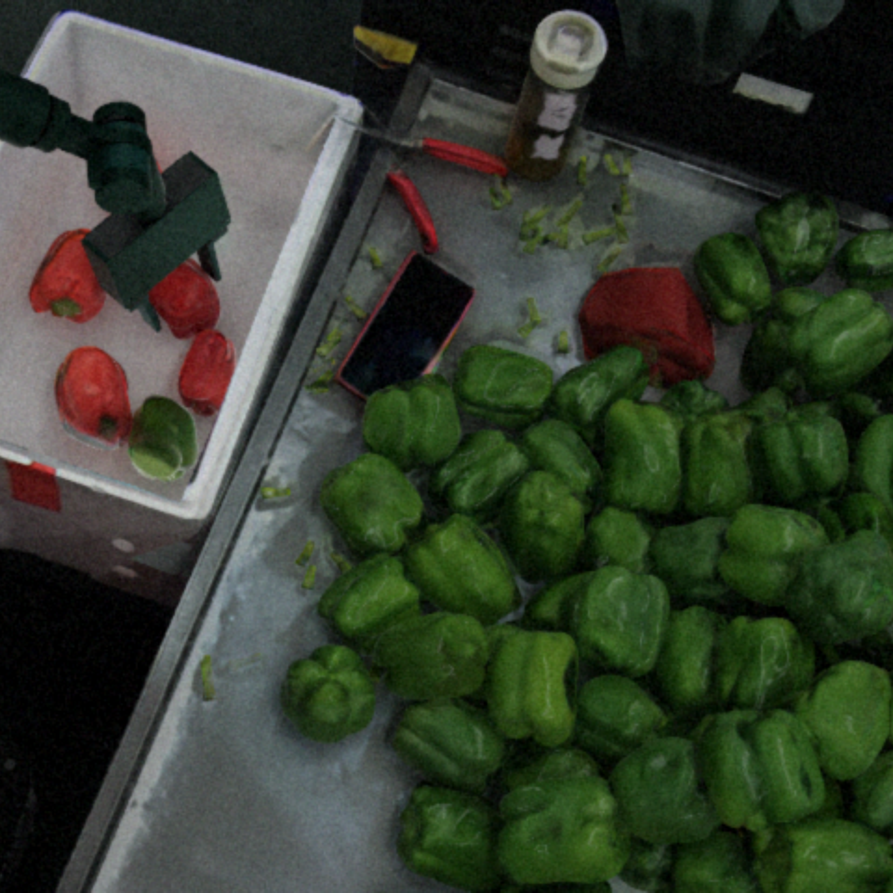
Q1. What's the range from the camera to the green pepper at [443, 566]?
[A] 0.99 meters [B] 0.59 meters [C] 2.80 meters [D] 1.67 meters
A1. D

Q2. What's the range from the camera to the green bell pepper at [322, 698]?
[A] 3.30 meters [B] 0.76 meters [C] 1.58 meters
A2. C

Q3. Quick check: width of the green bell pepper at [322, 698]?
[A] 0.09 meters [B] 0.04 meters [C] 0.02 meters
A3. A

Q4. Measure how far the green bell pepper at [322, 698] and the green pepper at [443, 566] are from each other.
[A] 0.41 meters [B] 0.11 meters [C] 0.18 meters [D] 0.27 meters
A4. C

